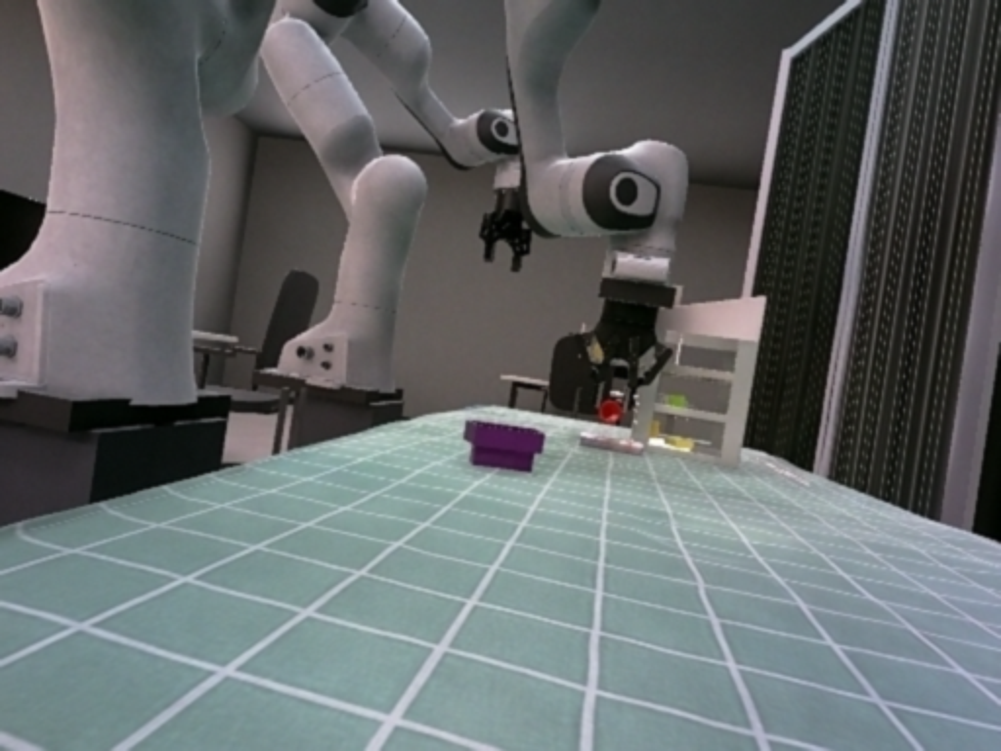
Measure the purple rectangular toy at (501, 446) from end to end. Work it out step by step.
Physical span ≈ 6.5 cm
Edge pixels: (467, 441), (541, 452)
Span in the image = √((541 - 467)² + (452 - 441)²) = 75 px
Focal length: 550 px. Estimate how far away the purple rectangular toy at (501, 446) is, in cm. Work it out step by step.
Distance = focal length × physical span / span in the image = 550 × 6.5 / 75 = 47.7 cm
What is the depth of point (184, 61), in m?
0.431
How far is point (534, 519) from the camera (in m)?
0.336
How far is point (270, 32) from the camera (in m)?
0.843
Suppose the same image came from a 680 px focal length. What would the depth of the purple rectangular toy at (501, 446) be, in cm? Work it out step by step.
Distance = focal length × physical span / span in the image = 680 × 6.5 / 75 = 58.9 cm
